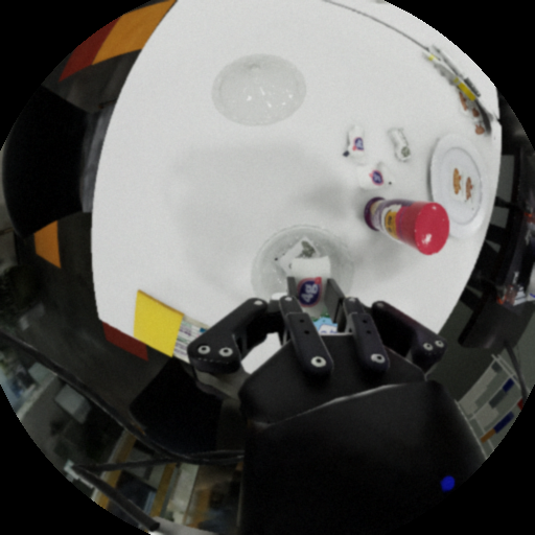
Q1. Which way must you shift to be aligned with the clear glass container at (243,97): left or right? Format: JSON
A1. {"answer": "left"}

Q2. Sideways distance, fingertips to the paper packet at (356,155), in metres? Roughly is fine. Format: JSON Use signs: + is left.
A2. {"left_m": -0.08}

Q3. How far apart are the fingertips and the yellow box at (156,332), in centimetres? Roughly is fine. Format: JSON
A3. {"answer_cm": 31}

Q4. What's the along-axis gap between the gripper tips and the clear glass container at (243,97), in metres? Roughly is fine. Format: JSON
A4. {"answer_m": 0.09}

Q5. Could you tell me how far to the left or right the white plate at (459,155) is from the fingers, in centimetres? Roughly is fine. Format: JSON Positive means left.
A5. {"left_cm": -29}

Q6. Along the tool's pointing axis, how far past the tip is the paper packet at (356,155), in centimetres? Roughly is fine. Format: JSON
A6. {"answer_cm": 10}

